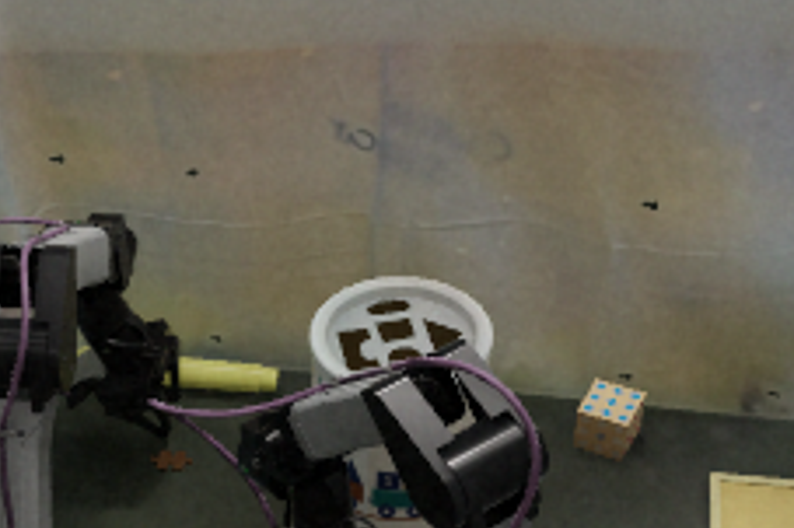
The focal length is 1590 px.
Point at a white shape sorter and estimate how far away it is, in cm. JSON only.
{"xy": [456, 312], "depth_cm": 161.6}
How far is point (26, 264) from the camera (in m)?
1.343
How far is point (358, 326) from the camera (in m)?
1.615
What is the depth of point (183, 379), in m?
1.858
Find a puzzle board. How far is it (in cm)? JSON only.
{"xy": [746, 512], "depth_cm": 166.8}
